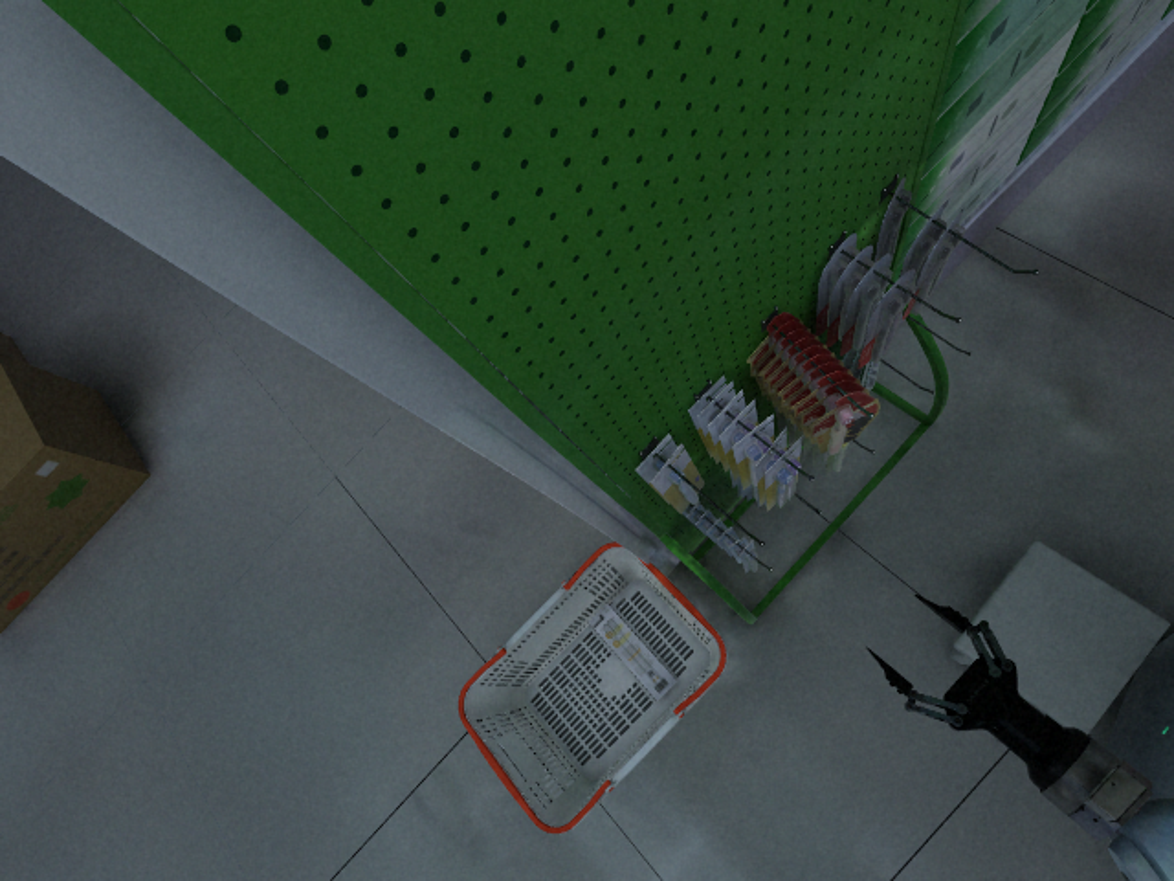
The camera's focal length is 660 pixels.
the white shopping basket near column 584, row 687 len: 514 mm
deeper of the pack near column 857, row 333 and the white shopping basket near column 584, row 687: the white shopping basket
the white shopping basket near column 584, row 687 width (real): 349 mm
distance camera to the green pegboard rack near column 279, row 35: 253 mm
